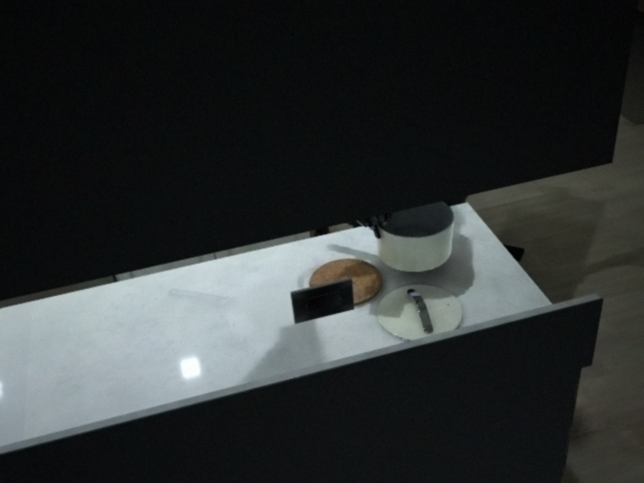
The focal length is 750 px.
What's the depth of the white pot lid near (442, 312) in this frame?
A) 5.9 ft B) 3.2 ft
A
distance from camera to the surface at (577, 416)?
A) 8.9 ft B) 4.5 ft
A
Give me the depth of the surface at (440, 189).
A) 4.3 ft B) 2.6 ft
A
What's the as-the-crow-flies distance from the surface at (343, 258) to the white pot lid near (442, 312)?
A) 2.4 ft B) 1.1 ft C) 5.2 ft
B
